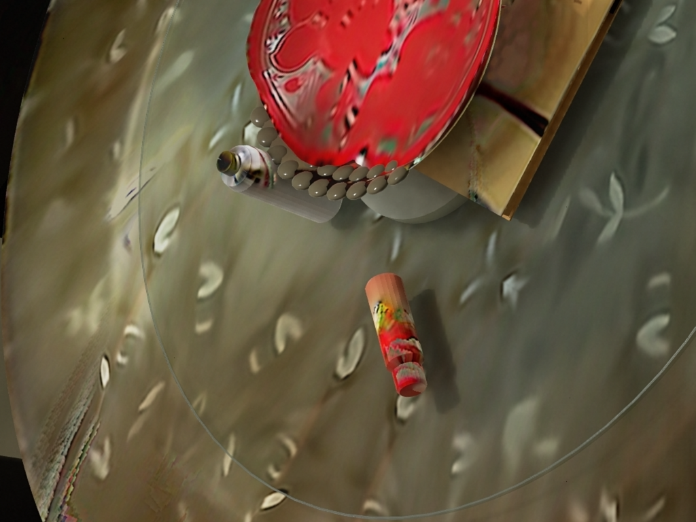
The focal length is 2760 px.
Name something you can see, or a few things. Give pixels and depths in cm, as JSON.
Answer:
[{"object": "small red bottle", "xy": [380, 292], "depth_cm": 266.6}]

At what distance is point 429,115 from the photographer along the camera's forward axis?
259.5 centimetres

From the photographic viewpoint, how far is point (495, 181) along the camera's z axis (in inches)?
103.45

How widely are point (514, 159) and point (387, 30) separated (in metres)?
0.183

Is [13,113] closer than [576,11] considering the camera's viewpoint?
No

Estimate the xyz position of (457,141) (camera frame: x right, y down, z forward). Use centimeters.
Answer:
(10.6, -11.6, 267.7)

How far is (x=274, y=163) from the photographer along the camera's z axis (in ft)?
8.932

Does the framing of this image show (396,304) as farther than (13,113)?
No

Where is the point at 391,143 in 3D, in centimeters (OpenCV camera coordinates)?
(4.2, -11.3, 263.7)

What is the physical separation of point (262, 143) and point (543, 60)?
304mm

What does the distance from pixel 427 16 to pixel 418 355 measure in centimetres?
32.5

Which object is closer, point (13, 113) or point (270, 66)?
point (270, 66)

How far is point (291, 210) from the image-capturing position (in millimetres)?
2764

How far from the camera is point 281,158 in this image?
2.722 meters

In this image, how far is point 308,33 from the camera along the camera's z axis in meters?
2.736

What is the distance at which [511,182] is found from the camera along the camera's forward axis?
261.3 centimetres

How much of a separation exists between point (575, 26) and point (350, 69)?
23.2 cm

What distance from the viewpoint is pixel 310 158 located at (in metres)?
2.695
